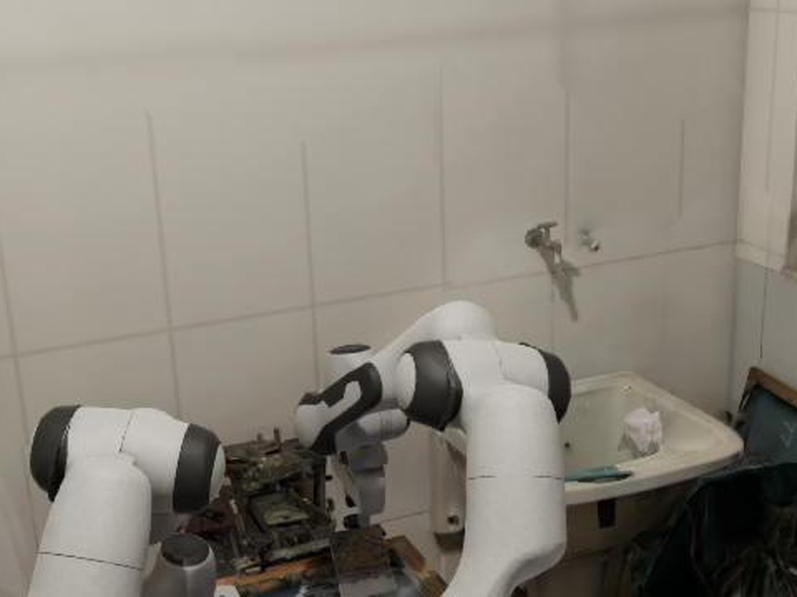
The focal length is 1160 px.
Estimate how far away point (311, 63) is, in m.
2.470
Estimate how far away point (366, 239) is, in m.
2.627
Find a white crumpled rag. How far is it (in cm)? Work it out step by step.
Pixel: (638, 428)
Edge pixels: (643, 407), (643, 452)
Size in pixels = 452 - 407 = 45 px
True size ~ 10.9 cm
Depth = focal length * true size / size in pixels = 1160 * 10.9 / 45 = 281.0 cm
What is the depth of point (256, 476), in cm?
235.1
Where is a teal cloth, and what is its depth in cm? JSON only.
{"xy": [608, 476], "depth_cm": 242.2}
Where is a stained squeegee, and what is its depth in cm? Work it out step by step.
Pixel: (347, 549)
Edge pixels: (335, 567), (388, 556)
Size in pixels = sqrt((388 - 335)**2 + (567 - 556)**2) = 54 px
True size ~ 9.6 cm
Depth = focal length * true size / size in pixels = 1160 * 9.6 / 54 = 206.2 cm
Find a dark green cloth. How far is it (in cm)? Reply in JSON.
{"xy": [719, 514], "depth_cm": 246.5}
